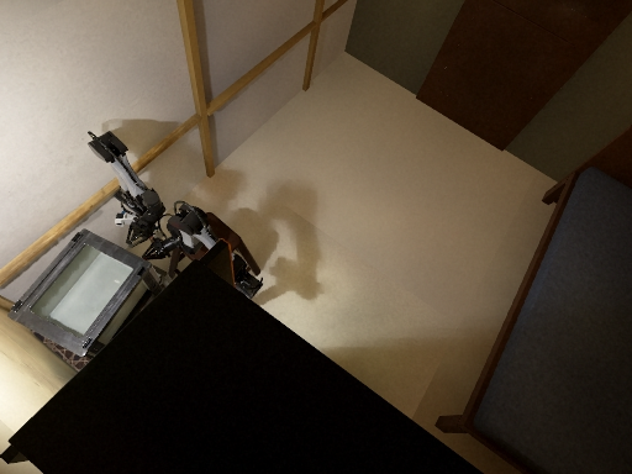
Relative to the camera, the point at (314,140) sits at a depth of 9.3 feet.
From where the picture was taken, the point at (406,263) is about 8.3 feet away.
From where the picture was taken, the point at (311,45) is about 8.7 feet away.
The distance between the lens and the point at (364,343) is 7.4 feet.
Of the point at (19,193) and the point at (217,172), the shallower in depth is the point at (19,193).
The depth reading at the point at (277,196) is 8.5 feet.
